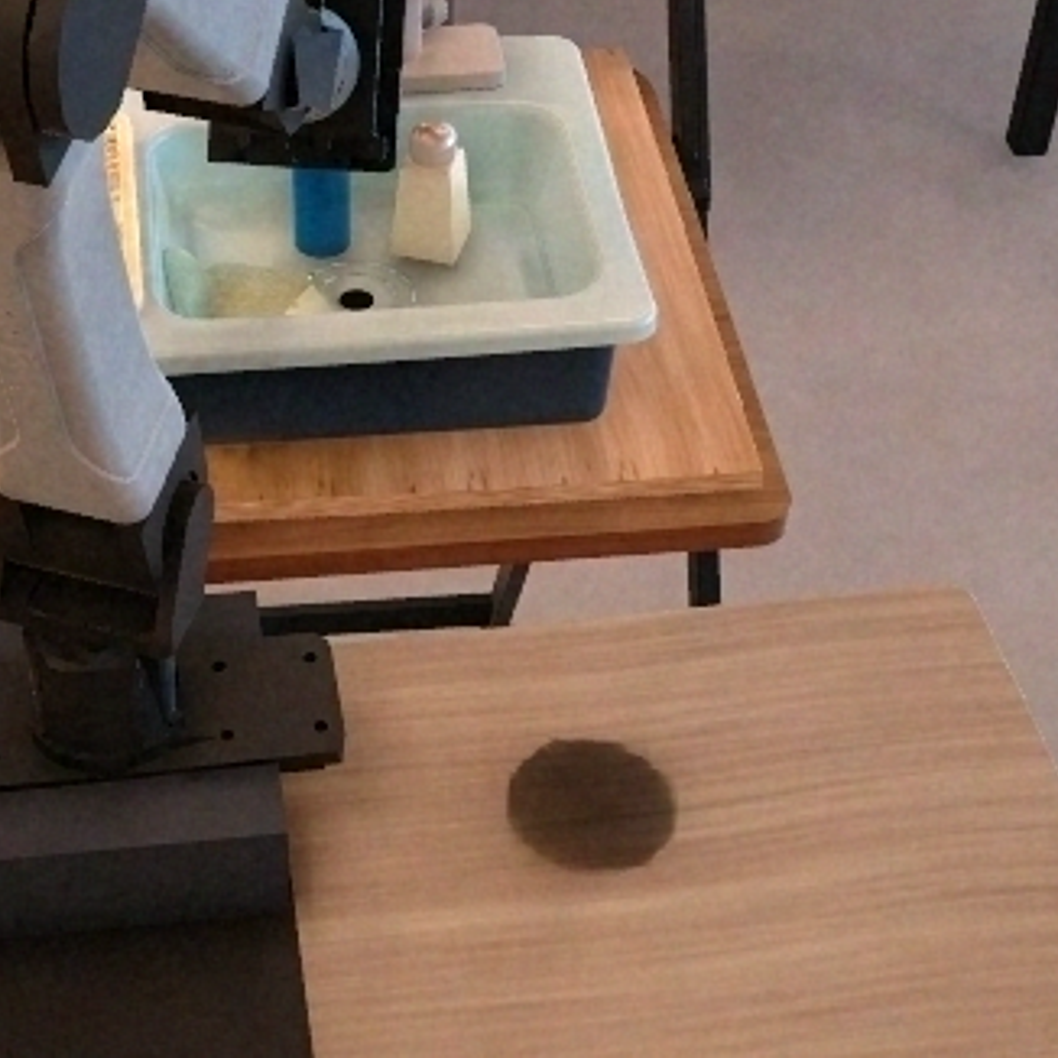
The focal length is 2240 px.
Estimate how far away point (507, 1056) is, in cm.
90.5
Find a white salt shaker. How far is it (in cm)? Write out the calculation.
Pixel: (439, 196)
Endpoints: (427, 259), (443, 120)
Size in pixels = sqrt((443 - 427)^2 + (259 - 120)^2) = 140 px
True size ≈ 7.8 cm
Depth = focal length * true size / size in pixels = 2240 * 7.8 / 140 = 124.8 cm
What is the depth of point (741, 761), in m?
1.012
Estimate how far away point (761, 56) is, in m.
2.658
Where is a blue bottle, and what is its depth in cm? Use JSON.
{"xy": [319, 235], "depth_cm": 119.4}
